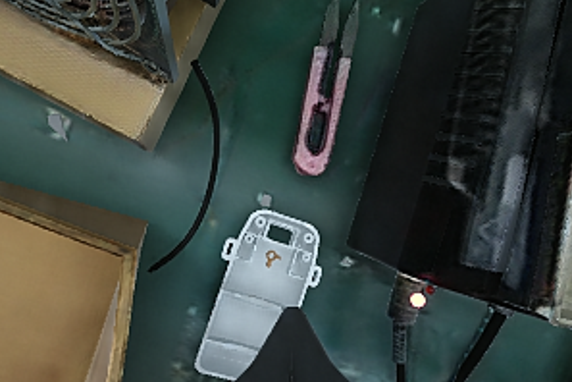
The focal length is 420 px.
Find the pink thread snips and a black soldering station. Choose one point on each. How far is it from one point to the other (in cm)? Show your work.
Pink thread snips: pixel (322, 134), depth ≈ 22.8 cm
Black soldering station: pixel (440, 182), depth ≈ 16.7 cm
Difference in the image plane ≈ 5.2 cm
Depth difference = 22.8 − 16.7 = 6.1 cm
Straight-line distance = √(difference in the image plane² + depth difference²) = √(5.2² + 6.1²) = 8.0 cm
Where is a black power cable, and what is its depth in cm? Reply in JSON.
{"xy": [478, 352], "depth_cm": 23.8}
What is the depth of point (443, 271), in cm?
16.2
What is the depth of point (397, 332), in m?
0.22
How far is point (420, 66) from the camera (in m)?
0.21
